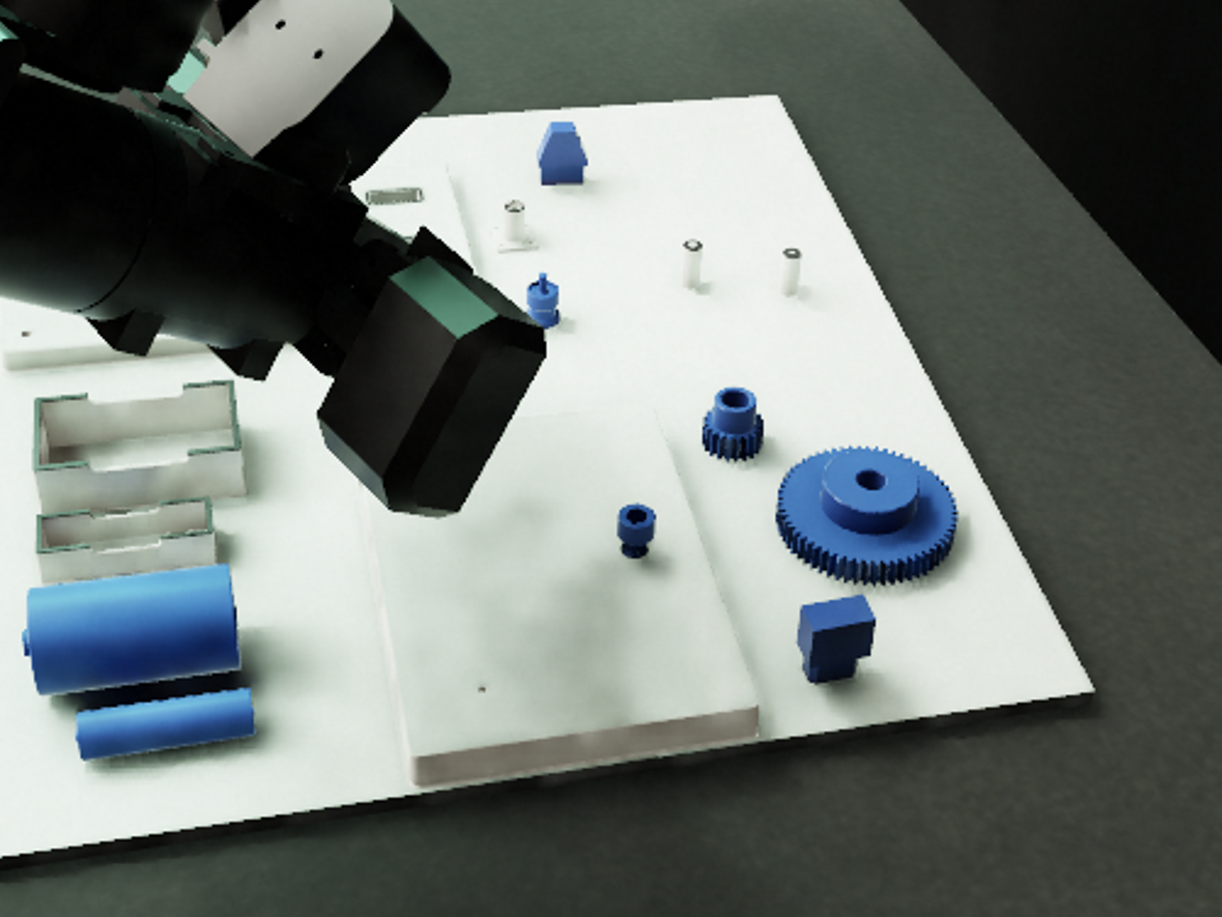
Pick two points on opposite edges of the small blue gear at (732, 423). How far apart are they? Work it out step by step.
True span ≈ 2.6 cm
Edge pixels: (732, 385), (732, 457)
Span in pixels = 457 − 385 = 72 px
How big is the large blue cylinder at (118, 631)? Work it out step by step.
True span ≈ 6.3 cm
Edge pixels: (22, 643), (236, 617)
Span in pixels = √((236 − 22)² + (643 − 617)²) = 216 px
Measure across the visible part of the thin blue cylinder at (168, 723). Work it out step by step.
True span ≈ 5.0 cm
Edge pixels: (76, 737), (253, 711)
Span in pixels = √((253 − 76)² + (737 − 711)²) = 179 px
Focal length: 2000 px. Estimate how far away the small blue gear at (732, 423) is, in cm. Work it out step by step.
Depth = focal length × true span / span in pixels = 2000 × 2.6 / 72 = 72.2 cm
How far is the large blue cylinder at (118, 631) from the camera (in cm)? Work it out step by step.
Depth = focal length × true span / span in pixels = 2000 × 6.3 / 216 = 58.3 cm
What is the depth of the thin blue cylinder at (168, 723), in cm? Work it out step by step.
Depth = focal length × true span / span in pixels = 2000 × 5.0 / 179 = 55.9 cm
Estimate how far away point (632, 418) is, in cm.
70.9
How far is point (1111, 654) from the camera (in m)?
0.66
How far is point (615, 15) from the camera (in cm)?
98.9
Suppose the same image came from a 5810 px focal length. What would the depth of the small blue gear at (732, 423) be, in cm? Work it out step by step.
Depth = focal length × true span / span in pixels = 5810 × 2.6 / 72 = 209.8 cm
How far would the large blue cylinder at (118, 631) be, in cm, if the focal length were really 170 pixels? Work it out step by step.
Depth = focal length × true span / span in pixels = 170 × 6.3 / 216 = 5.0 cm
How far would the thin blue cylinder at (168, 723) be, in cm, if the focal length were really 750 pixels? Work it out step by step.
Depth = focal length × true span / span in pixels = 750 × 5.0 / 179 = 20.9 cm
